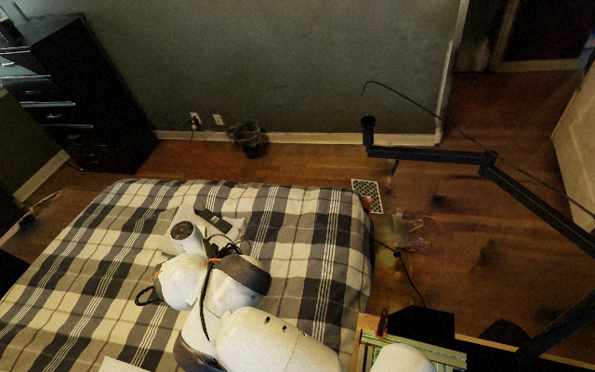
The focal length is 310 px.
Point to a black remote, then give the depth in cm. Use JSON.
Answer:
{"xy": [206, 214], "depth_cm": 145.6}

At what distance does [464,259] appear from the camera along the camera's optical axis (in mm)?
1769

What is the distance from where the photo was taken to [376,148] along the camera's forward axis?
71.0 cm

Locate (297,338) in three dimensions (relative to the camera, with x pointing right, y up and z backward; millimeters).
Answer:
(1, -232, -467)

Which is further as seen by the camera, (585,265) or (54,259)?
(585,265)

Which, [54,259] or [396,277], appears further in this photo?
[396,277]

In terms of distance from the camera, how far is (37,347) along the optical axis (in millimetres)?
1152

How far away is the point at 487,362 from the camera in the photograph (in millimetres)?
825

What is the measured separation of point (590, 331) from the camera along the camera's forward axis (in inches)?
56.47

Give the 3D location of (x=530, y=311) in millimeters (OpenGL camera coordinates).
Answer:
(1166, -626, -1533)

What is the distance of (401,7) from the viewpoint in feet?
5.874

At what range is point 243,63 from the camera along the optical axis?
229.4 cm

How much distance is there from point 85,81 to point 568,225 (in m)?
2.844

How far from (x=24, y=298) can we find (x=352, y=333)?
1.398 metres

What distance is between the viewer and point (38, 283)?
1.353 metres

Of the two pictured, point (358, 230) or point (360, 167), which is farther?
point (360, 167)

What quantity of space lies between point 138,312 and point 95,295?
0.239m

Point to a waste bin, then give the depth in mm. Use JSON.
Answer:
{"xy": [255, 145], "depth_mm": 2569}

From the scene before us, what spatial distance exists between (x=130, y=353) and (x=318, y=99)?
195.7 centimetres
